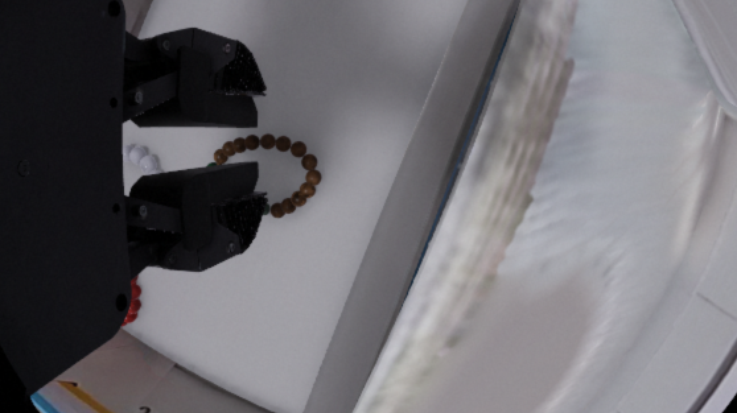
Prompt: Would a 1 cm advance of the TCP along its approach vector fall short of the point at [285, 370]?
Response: yes

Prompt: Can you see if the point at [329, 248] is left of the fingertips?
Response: no

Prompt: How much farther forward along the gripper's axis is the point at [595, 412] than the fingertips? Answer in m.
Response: 0.030 m

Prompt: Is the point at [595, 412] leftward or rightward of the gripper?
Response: right

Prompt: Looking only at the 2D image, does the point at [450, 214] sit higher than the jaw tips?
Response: no

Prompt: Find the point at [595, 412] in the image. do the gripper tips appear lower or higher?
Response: higher

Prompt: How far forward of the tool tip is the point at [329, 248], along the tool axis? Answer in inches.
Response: 0.8 in

